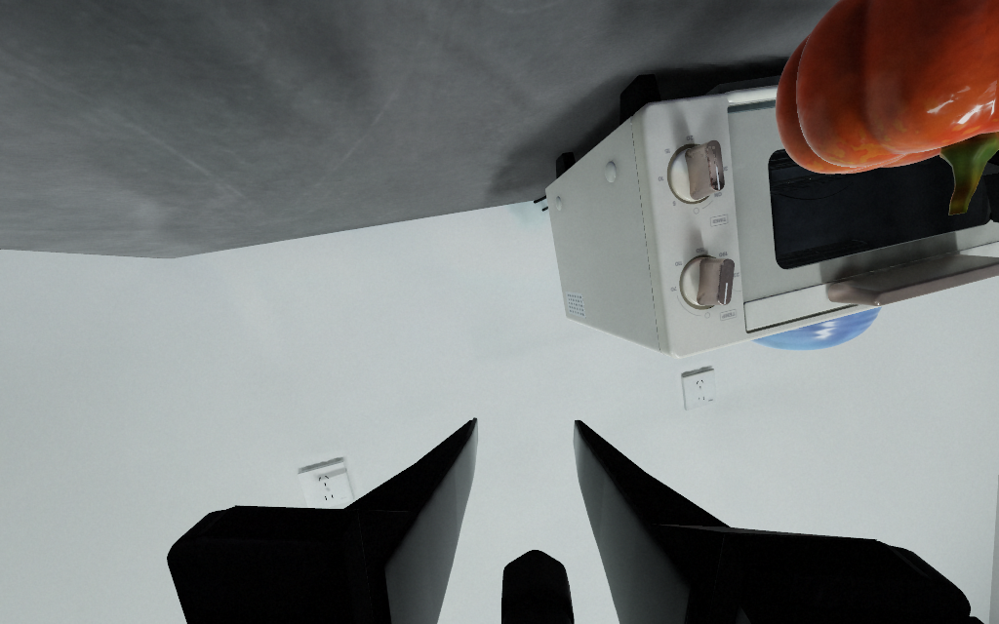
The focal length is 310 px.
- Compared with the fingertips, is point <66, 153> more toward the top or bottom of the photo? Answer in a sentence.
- Point <66, 153> is closer to the top edge than the fingertips.
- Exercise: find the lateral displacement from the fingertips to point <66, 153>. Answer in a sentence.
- It's 27.4 centimeters to the left.
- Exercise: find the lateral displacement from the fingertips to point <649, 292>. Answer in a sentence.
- It's 9.4 centimeters to the right.
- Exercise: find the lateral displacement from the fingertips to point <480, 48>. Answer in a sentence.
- It's 2.5 centimeters to the left.
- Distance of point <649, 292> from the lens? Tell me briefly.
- Around 23.6 centimeters.
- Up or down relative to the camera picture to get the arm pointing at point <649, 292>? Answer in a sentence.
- Shift up, then it points at point <649, 292>.
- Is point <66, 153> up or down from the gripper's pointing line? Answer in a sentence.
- You'd move up.
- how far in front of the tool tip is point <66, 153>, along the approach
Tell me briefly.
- Point <66, 153>: 7.5 centimeters.
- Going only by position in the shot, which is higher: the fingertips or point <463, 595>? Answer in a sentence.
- The fingertips are higher in the shot.
